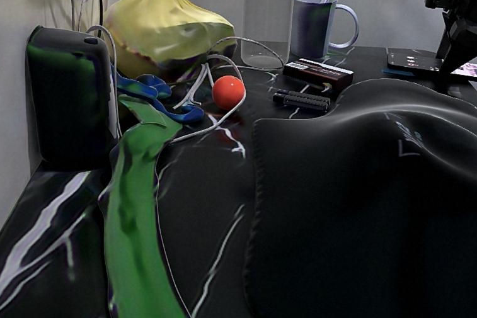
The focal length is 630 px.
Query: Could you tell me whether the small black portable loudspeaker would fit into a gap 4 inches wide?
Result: yes
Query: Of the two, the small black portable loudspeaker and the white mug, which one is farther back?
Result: white mug
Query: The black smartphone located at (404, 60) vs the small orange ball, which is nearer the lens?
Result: small orange ball
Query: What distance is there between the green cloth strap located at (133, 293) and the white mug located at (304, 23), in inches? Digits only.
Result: 25.6
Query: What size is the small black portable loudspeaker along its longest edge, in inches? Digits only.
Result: 5.8
